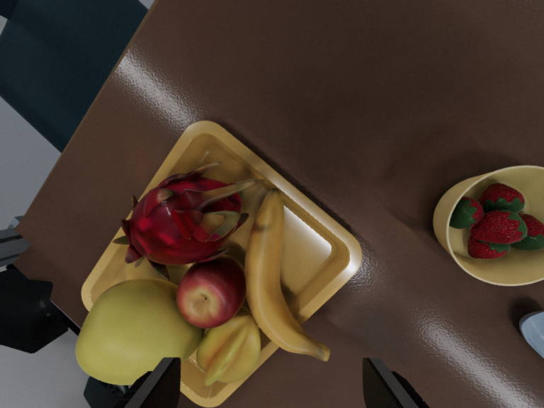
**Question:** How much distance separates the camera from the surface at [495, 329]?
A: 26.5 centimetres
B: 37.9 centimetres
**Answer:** A

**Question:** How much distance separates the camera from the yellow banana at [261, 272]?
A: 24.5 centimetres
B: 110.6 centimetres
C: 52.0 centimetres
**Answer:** A

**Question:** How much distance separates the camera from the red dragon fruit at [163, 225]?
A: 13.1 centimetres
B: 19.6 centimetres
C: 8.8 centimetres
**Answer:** B

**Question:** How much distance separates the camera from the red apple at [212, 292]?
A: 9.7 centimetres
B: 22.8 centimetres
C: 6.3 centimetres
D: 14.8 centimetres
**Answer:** B

